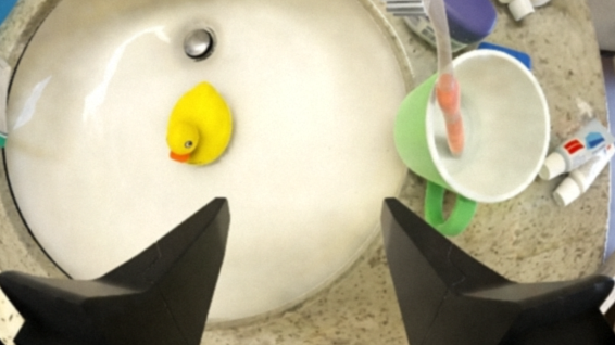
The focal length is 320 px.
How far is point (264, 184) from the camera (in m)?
0.34
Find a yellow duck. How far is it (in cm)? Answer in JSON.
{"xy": [200, 131], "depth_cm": 32.1}
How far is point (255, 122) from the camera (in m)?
0.36
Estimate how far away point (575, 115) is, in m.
0.23
